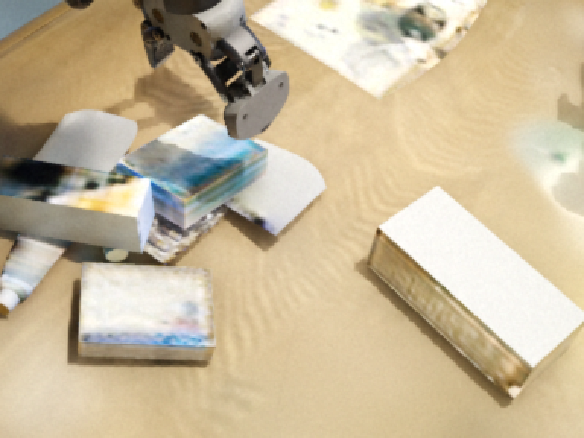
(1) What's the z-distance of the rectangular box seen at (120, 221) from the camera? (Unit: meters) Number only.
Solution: 0.796
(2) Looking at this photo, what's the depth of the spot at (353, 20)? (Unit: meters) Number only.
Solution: 1.075
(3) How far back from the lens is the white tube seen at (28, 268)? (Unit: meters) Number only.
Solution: 0.810
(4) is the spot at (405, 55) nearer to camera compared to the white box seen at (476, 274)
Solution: no
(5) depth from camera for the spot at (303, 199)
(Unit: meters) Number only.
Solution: 0.892
